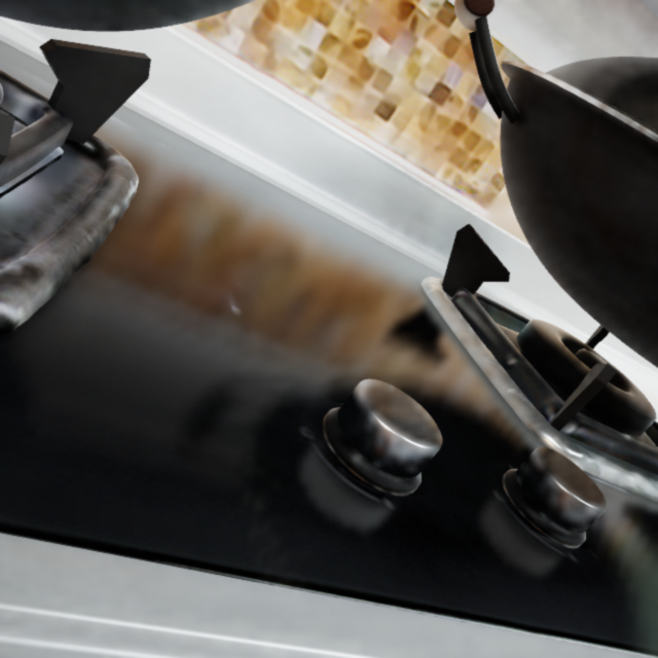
Please give distance of the stove knob seen at (576, 506) from the pot seen at (586, 204).
Answer:
~17.0 cm.
Find the real distance, not the image one, between point (89, 354) and the black angular bracket seen at (86, 79).
Answer:
~18.6 cm.
Can you measure point (173, 295) to point (591, 103)?
Answer:
~23.8 cm.
Work out how far the stove knob seen at (576, 506) is from the camera's viewpoint.
Answer:
~31.6 cm.
Distance from camera: which is greater, the black angular bracket seen at (86, 79) or point (173, 295)?
Answer:
The black angular bracket seen at (86, 79).
